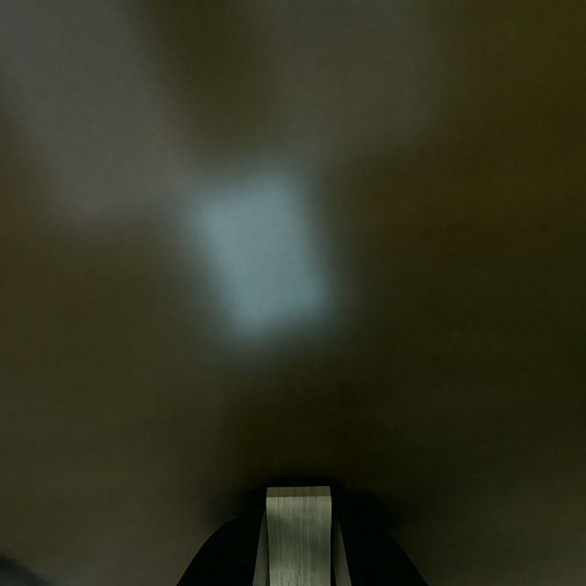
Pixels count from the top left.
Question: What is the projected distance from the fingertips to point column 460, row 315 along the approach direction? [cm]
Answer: 0.5 centimeters more.

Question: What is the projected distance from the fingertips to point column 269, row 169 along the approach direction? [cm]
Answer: 0.5 centimeters more.

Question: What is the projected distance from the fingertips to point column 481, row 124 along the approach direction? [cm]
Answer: 0.5 centimeters more.

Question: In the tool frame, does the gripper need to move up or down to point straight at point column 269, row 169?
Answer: Go up.

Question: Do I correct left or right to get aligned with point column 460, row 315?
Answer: Confirmed: right.

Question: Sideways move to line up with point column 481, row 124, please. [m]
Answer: 0.037 meters right, roughly.

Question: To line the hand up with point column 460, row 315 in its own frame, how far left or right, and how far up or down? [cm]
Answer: Move 4.0 centimeters right and 7.0 centimeters up.

